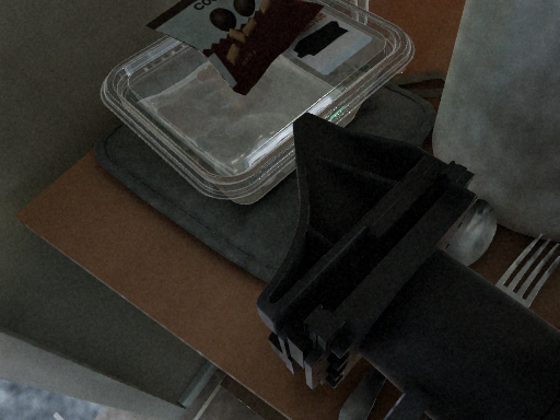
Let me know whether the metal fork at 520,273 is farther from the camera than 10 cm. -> Yes.
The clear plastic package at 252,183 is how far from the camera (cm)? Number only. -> 22.2
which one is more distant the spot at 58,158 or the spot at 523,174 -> spot at 58,158
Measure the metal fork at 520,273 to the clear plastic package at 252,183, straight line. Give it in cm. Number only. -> 18.3
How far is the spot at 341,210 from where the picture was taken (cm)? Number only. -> 18.0
